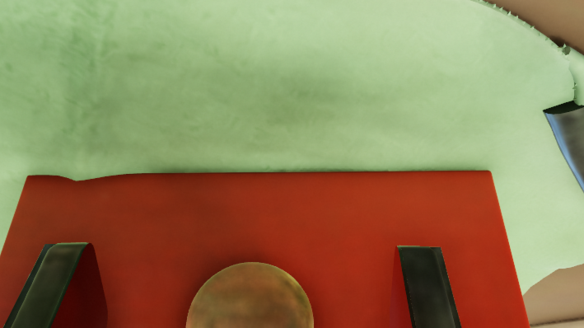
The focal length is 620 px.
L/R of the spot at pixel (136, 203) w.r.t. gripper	left
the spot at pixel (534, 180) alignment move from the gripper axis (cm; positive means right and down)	(7.1, 1.7)
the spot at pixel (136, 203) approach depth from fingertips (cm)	3.4
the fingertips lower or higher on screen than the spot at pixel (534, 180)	lower
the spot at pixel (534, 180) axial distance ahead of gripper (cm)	4.6
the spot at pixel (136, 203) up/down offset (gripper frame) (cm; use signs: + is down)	1.4
